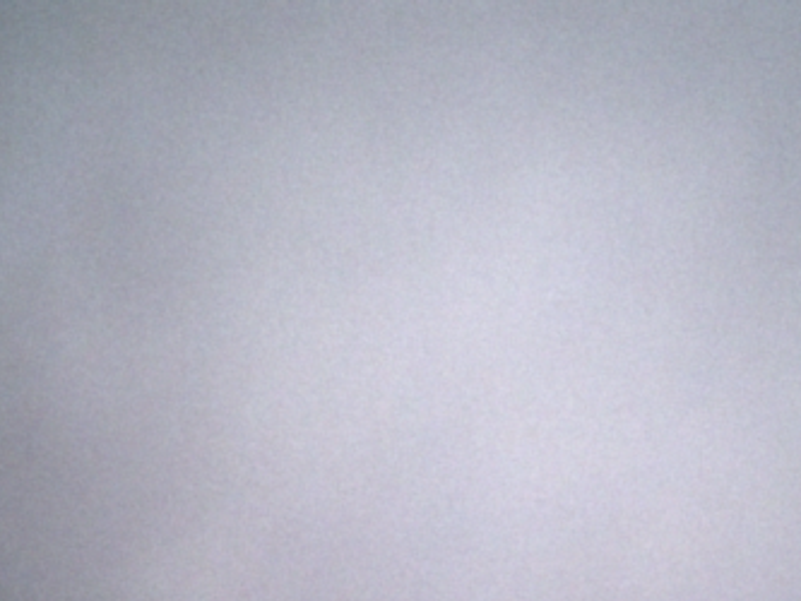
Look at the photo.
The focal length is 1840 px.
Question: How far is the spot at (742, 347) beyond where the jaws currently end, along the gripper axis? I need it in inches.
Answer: 15 inches.

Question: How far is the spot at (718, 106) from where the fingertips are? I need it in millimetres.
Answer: 376 millimetres.

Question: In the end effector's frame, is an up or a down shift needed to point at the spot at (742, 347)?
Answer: Down.

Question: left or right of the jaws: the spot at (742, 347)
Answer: Right.

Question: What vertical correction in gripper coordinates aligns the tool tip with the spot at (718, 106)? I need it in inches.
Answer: Down 2 inches.

